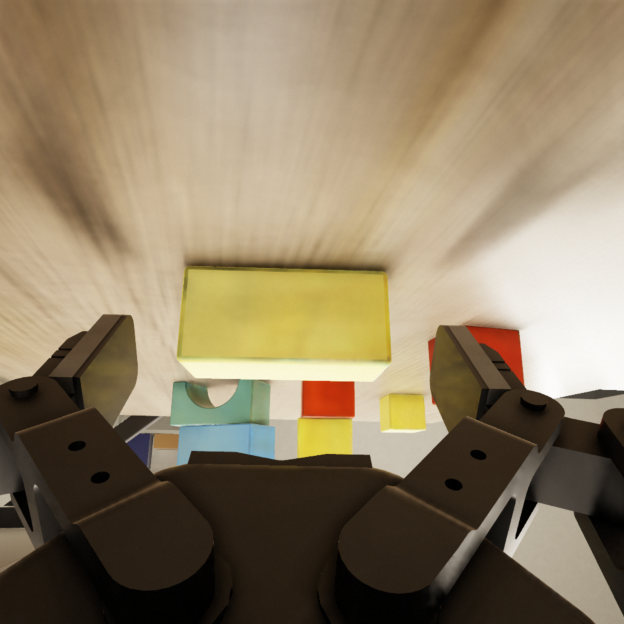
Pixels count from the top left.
What's the forward offset of the green block at column 255, row 399 from the fingertips along the tool axis? Measure in inches.
6.1
What's the vertical misalignment between the gripper heading and the surface at column 124, row 409, seen in the wrist cam? Measure in inches. Positive means down.
9.2
Please give the horizontal and the vertical move that line up the jaws with the green block at column 255, row 399. Measure in inches. Use signs: + is left and down.
1.0, 4.6
Depth to the yellow cube at column 393, row 405, please. Measure in inches.
15.9
